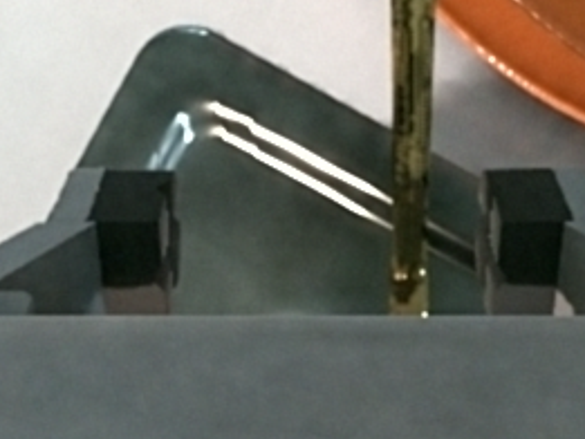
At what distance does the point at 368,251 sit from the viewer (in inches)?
12.19

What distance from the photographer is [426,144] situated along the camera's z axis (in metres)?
0.162

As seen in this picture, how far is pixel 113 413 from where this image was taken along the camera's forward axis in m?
0.093

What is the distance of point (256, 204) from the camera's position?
0.310 meters

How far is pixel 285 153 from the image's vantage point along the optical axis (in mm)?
304

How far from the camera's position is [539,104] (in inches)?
11.73

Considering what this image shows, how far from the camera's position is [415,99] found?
0.528 feet

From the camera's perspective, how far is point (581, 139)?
0.299m

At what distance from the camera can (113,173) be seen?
0.148 metres
